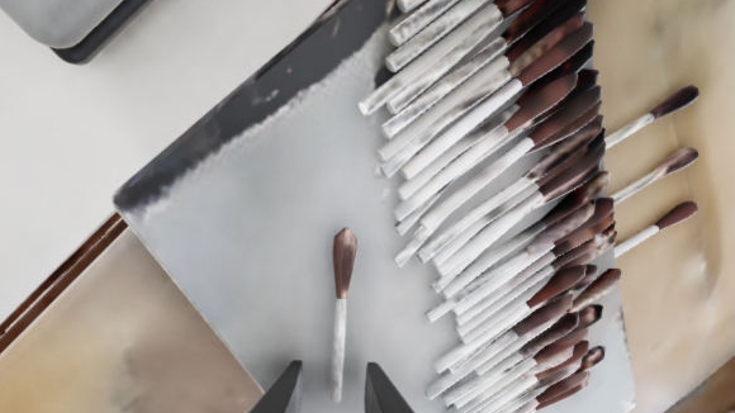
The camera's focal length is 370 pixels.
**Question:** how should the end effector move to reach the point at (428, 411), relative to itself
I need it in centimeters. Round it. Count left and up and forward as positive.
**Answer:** [-3, -3, 1]

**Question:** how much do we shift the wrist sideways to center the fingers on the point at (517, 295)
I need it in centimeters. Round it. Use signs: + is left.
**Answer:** -6

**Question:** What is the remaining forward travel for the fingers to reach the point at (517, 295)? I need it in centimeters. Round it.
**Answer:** 2

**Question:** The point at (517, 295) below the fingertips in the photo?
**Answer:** no

